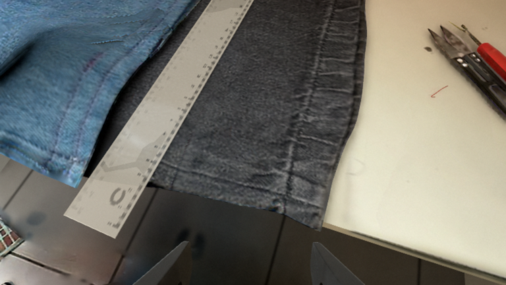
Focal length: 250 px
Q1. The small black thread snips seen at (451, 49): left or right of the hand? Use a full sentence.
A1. The small black thread snips seen at (451, 49) is positioned to the gripper's right.

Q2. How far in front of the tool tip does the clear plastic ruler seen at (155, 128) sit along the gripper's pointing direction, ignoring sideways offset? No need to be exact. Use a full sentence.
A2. The approach depth from the fingertips to the clear plastic ruler seen at (155, 128) is about 7cm.

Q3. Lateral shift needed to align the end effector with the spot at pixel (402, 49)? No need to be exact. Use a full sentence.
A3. Laterally, the spot at pixel (402, 49) lies away from the gripper tips by 12cm to the right.

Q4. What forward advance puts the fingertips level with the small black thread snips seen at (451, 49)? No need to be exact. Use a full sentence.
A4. Along where the gripper points, the separation between its tips and the small black thread snips seen at (451, 49) is 13cm.

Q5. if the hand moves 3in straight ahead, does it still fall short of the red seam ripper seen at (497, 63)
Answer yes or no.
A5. yes

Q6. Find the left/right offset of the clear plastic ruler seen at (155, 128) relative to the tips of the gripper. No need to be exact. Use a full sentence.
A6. Laterally, the clear plastic ruler seen at (155, 128) lies away from the gripper tips by 6cm to the left.

